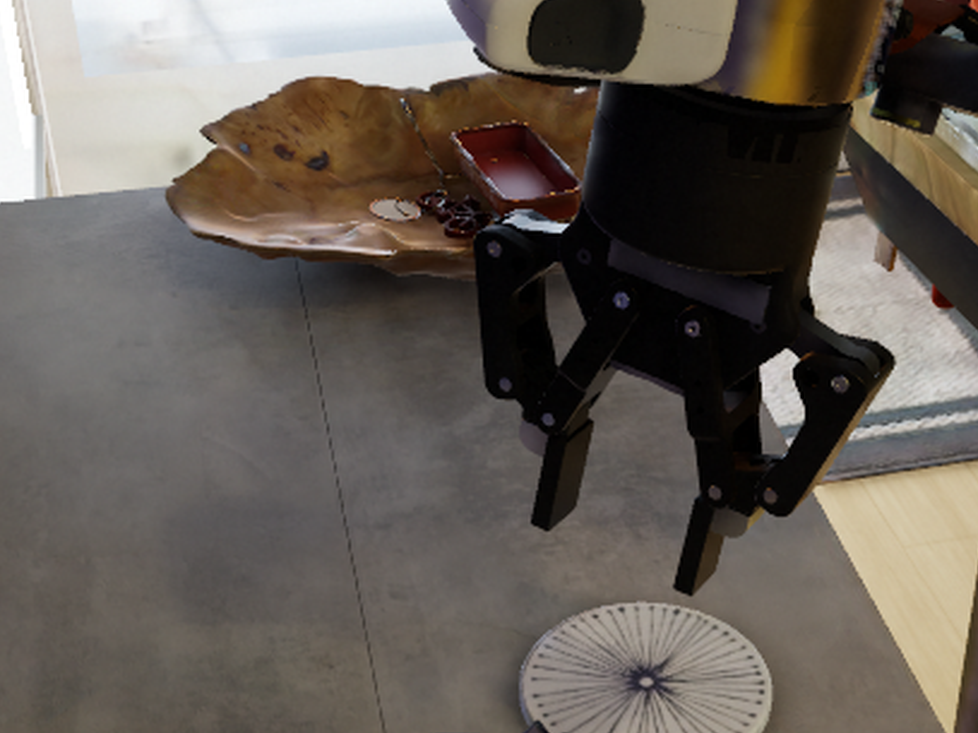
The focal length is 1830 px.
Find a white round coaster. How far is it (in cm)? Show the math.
Pixel: (606, 710)
Opposite edges: (519, 692), (771, 692)
Apparent size = 771 - 519 = 252 px
Actual size ≈ 10.3 cm
Depth = focal length * actual size / apparent size = 1830 * 10.3 / 252 = 74.8 cm
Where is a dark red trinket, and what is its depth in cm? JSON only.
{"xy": [438, 207], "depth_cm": 108.4}
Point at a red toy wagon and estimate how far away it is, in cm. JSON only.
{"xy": [537, 171], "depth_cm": 107.1}
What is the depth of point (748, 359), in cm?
56.5
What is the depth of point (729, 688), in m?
0.749
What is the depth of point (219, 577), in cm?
82.3
